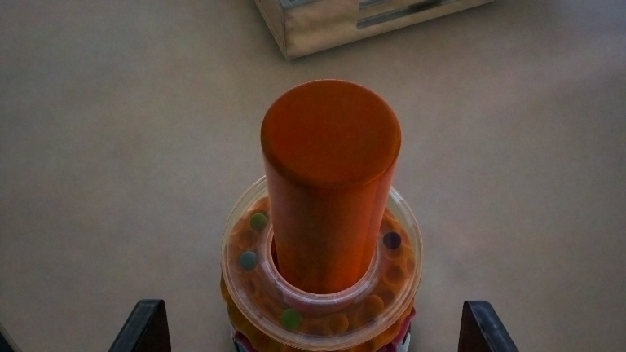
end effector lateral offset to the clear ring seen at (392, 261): right: 3.0 cm
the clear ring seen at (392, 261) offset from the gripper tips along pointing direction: 3.4 cm
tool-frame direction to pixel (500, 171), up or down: down
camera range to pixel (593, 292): 30.7 cm
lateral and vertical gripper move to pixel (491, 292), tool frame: right: 11.5 cm / down: 8.6 cm
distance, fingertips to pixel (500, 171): 25.2 cm
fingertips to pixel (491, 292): 19.6 cm
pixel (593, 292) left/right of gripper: right
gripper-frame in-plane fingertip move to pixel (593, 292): right: 18.0 cm / down: 8.7 cm
